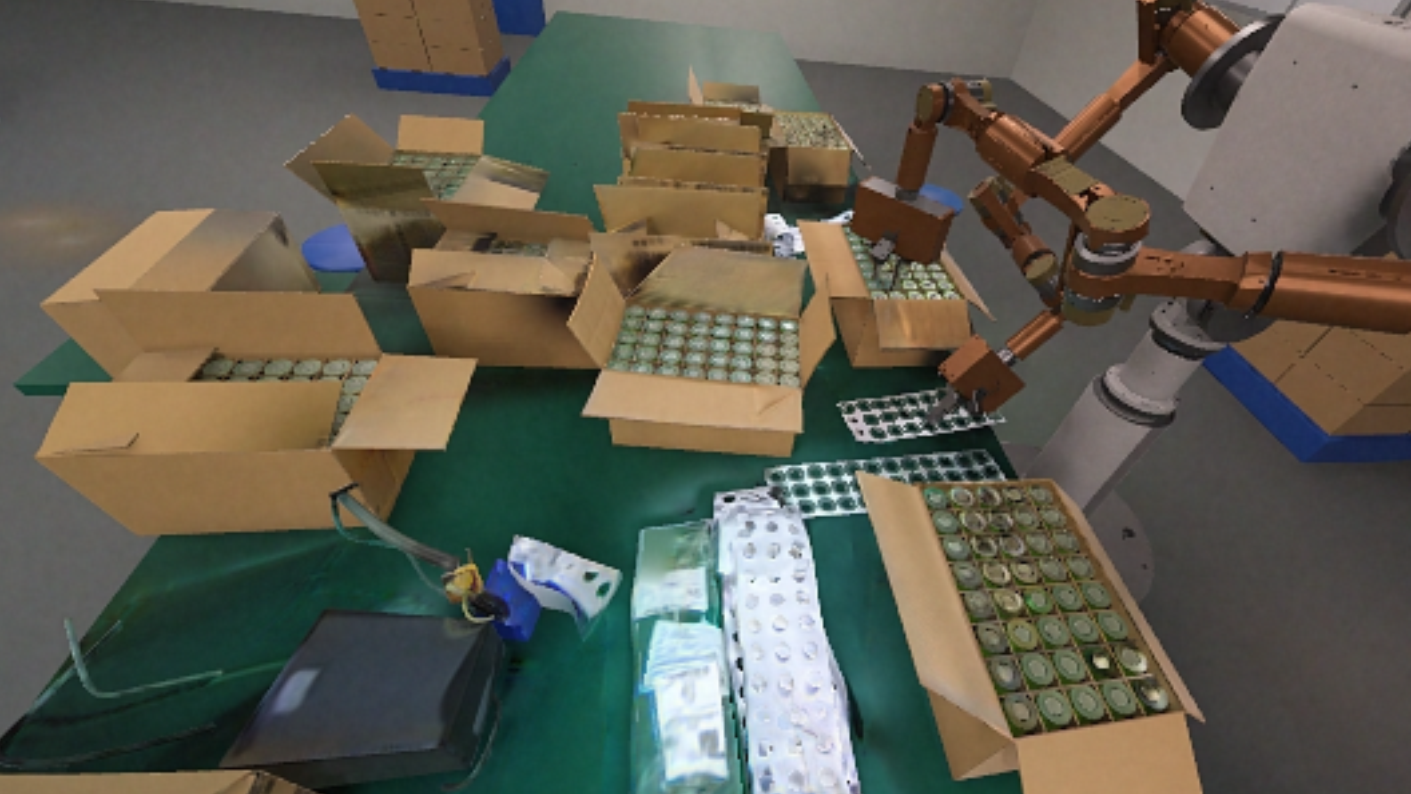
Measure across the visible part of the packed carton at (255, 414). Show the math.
True size ≈ 31.2 cm
Endpoints: (254, 531), (258, 291)
Apparent size = √((258 − 254)² + (531 − 291)²) = 240 px
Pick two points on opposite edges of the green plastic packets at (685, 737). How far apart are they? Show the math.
True size ≈ 12.0 cm
Endpoints: (630, 737), (742, 737)
Apparent size = 742 − 630 = 112 px
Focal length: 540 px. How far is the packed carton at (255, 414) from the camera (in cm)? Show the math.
Depth = focal length × true size ÷ apparent size = 540 × 31.2 ÷ 240 = 70.2 cm
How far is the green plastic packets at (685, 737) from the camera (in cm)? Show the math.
Depth = focal length × true size ÷ apparent size = 540 × 12.0 ÷ 112 = 57.9 cm
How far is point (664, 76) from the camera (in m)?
2.350
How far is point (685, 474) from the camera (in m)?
0.868
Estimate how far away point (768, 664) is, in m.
0.663
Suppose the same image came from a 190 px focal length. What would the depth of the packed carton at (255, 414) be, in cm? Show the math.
Depth = focal length × true size ÷ apparent size = 190 × 31.2 ÷ 240 = 24.7 cm
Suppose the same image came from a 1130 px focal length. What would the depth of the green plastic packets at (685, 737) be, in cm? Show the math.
Depth = focal length × true size ÷ apparent size = 1130 × 12.0 ÷ 112 = 121.1 cm
